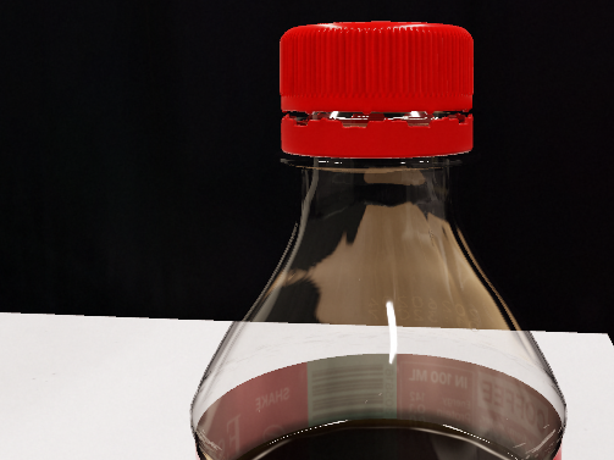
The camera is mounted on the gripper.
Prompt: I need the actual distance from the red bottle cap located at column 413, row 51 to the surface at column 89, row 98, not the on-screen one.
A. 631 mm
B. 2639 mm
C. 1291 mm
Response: C

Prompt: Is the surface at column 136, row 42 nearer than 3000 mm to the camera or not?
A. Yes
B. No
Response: A

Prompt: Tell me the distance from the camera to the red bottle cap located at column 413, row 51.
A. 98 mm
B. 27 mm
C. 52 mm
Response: A

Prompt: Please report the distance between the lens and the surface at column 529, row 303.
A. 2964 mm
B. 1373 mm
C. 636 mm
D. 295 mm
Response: B

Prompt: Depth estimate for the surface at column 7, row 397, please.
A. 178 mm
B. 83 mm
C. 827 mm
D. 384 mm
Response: D

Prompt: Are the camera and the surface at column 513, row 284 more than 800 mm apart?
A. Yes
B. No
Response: A

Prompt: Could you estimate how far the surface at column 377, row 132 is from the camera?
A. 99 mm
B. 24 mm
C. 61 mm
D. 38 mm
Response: A

